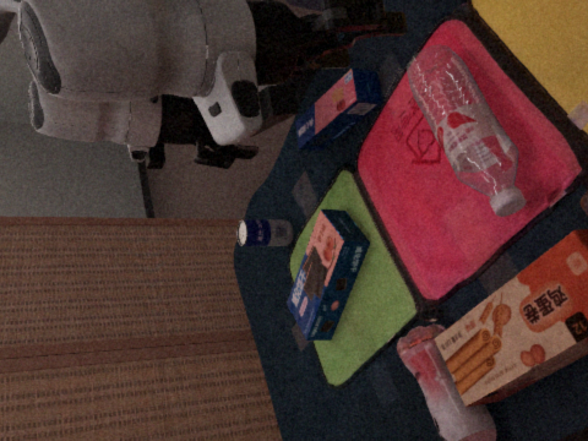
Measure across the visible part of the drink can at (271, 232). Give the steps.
Actual span ≈ 11.3 cm
Edges: (236, 232), (292, 232)
Span in pixels = 292 − 236 = 56 px
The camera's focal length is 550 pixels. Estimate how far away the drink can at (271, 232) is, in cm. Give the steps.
Depth = focal length × actual span ÷ span in pixels = 550 × 11.3 ÷ 56 = 111.0 cm
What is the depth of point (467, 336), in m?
0.610
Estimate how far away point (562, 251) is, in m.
0.504
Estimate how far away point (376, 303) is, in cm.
84.7
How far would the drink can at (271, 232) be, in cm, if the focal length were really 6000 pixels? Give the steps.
Depth = focal length × actual span ÷ span in pixels = 6000 × 11.3 ÷ 56 = 1210.7 cm
